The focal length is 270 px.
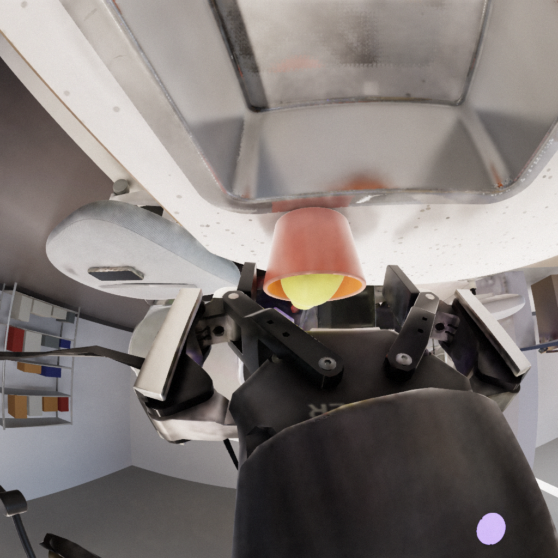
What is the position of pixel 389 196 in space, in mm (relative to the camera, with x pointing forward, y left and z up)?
(129, -58, 43)

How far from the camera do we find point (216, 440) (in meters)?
0.076

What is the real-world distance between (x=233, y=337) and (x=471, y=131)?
184 mm

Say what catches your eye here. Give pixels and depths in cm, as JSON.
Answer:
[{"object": "phone", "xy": [123, 275], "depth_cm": 55.9}]

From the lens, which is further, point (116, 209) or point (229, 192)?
point (116, 209)

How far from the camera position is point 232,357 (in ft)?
2.174

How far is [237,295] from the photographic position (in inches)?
4.63

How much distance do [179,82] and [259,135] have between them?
76 millimetres

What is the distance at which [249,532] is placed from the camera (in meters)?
0.034

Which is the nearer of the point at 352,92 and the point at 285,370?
the point at 285,370

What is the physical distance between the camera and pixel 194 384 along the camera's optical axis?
0.077 meters

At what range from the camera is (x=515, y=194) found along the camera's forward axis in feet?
0.367

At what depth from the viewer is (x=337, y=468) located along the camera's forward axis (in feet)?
0.114

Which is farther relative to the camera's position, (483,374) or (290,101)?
(290,101)

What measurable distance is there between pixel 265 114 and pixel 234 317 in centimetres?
12.7

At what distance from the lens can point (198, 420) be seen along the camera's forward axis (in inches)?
2.75

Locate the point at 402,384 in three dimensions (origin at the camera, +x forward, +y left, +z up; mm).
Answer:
(75, -39, -33)

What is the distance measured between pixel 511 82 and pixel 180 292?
19.4 cm
